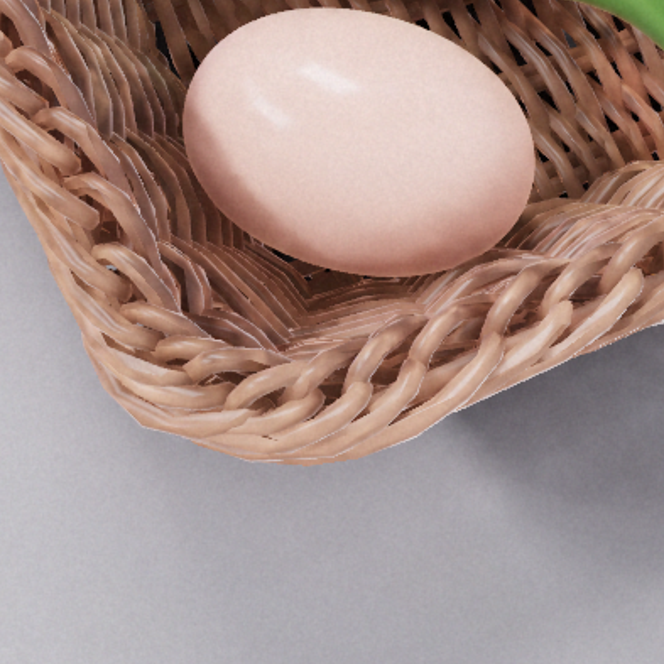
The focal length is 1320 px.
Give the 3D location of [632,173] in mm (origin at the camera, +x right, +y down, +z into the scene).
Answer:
(53, -28, 232)

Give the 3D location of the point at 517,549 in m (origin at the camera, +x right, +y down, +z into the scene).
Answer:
(0.033, 0.038, 0.234)

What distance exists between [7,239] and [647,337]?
12.0cm

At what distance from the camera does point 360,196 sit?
198 millimetres

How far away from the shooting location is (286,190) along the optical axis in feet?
0.659

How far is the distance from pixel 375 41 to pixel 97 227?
0.170 feet

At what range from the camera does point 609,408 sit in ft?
0.792

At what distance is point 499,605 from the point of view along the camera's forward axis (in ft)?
0.757

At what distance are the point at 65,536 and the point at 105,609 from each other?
1.4cm

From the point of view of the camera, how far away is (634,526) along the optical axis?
0.236 m

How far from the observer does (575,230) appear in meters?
0.211

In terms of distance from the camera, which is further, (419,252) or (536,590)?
(536,590)

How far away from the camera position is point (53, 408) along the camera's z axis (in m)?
0.236

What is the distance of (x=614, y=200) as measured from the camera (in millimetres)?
226

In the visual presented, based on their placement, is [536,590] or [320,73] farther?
[536,590]

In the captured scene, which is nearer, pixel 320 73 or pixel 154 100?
pixel 320 73

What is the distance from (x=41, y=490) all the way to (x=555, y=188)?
0.106 meters
